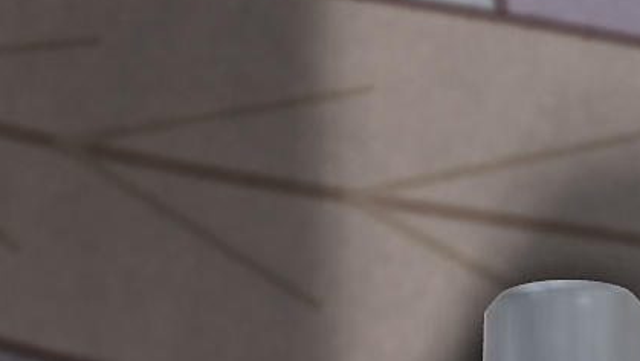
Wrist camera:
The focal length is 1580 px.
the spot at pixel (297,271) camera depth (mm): 139
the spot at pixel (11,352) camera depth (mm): 140
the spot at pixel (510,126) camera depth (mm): 140
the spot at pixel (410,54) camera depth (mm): 144
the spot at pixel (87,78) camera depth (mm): 147
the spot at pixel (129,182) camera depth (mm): 143
